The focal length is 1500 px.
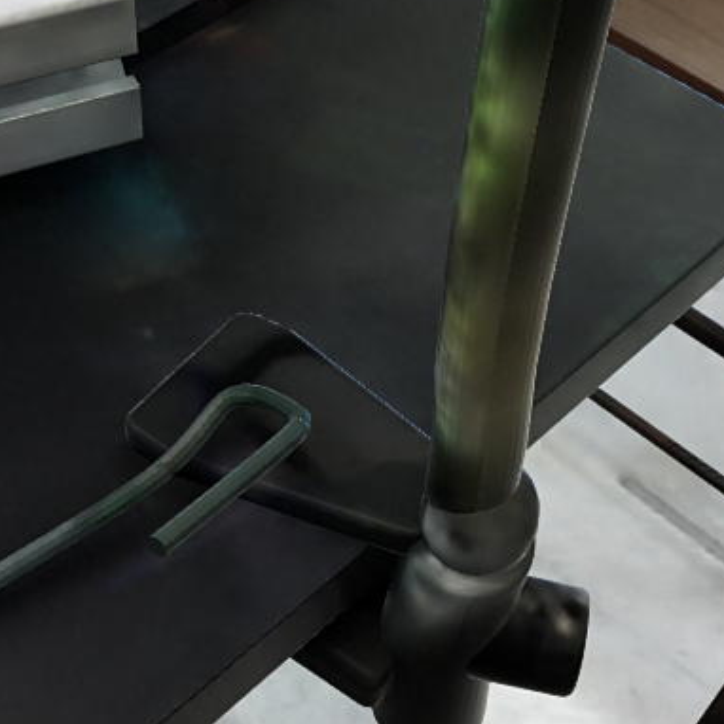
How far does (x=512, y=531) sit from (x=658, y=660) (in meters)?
0.947

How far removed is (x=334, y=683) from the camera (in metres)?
0.302

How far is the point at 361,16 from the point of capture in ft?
1.293

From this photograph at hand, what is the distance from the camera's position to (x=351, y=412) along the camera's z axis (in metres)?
0.293

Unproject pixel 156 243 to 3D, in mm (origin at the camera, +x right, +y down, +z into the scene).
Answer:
(-46, -26, 332)

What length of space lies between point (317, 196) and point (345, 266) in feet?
0.078

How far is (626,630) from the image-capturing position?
1183 mm

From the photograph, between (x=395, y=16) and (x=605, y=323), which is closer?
(x=605, y=323)

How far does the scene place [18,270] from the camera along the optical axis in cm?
32.4

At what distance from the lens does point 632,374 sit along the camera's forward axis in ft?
4.485

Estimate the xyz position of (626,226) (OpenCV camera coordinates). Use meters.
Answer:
(0.061, -0.031, 0.344)

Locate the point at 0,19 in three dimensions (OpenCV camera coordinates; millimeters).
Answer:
(-72, -69, 301)

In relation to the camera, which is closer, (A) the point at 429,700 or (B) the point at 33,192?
(A) the point at 429,700

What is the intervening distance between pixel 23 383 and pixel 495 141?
13.4cm

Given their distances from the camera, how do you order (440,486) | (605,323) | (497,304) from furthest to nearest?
(605,323)
(440,486)
(497,304)

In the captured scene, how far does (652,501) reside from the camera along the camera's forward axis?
127.1 centimetres

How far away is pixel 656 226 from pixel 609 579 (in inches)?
35.59

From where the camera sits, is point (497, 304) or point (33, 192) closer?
point (497, 304)

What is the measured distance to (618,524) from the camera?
1252mm

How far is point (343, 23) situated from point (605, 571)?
0.891 metres

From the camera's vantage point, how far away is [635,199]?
1.151 ft

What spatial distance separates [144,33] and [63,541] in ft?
0.504

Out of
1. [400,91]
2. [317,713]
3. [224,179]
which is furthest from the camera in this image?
[317,713]
